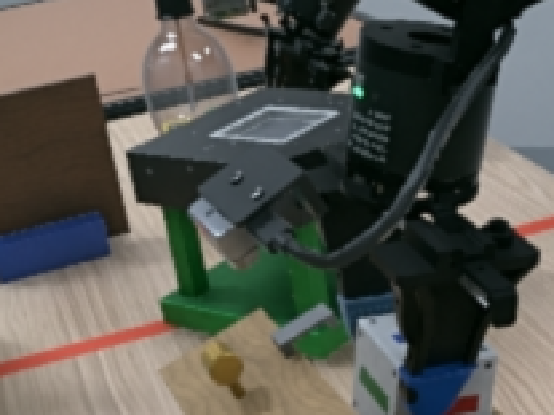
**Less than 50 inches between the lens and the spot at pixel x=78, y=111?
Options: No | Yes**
Yes

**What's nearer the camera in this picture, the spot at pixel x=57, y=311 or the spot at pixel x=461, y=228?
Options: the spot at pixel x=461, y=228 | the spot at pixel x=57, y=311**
the spot at pixel x=461, y=228

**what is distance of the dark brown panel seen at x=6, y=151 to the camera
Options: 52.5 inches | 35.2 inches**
35.2 inches

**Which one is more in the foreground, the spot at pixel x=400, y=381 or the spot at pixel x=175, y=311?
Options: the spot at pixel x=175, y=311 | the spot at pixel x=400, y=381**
the spot at pixel x=400, y=381

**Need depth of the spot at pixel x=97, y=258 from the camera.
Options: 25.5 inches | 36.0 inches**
36.0 inches

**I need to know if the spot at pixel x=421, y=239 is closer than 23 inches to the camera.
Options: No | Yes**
Yes

